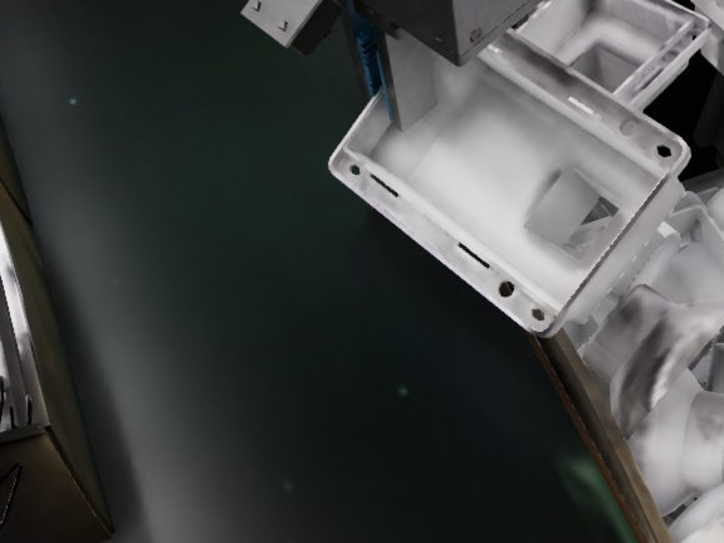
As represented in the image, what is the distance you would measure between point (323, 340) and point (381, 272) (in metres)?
0.050

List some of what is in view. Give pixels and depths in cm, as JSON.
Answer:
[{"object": "white housing", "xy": [524, 151], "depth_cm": 49.5}]

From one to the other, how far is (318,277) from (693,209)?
0.235 meters

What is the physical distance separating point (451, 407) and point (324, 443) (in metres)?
0.063

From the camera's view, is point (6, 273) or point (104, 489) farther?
point (104, 489)

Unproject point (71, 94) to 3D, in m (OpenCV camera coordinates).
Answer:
(-0.176, -0.107, 0.652)

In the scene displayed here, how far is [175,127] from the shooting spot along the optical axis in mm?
633

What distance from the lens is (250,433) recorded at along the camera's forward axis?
519 millimetres

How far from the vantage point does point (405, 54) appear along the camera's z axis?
454 millimetres

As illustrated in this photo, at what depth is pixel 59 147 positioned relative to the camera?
62.8cm

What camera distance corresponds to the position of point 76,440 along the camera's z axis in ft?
1.533

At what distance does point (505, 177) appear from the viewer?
497 millimetres

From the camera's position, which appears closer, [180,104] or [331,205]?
[331,205]

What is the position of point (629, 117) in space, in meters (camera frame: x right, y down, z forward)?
(0.108, -0.062, 0.443)

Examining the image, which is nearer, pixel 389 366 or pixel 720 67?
pixel 389 366

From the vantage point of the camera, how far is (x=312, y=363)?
53.9cm

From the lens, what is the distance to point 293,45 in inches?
16.05

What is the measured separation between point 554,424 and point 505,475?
36mm
